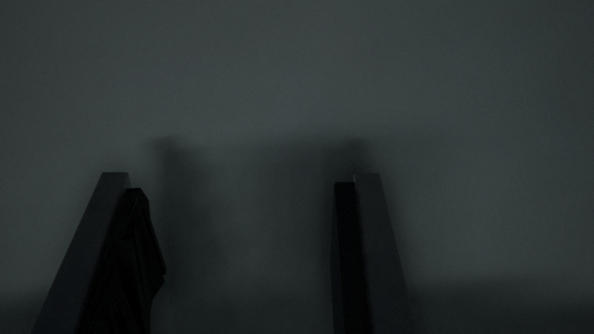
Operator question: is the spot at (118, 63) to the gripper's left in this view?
Yes
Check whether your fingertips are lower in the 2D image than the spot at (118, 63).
Yes.
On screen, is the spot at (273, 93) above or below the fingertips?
In the image, the spot at (273, 93) is above the fingertips.
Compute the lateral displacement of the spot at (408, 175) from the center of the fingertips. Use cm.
It's 3.0 centimeters to the right.
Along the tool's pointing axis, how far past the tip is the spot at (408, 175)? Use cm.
2.0 centimeters from the fingertips.
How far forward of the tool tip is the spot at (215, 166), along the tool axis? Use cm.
2.1 centimeters more.
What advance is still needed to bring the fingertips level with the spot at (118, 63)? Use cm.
About 3.1 centimeters, forward only.
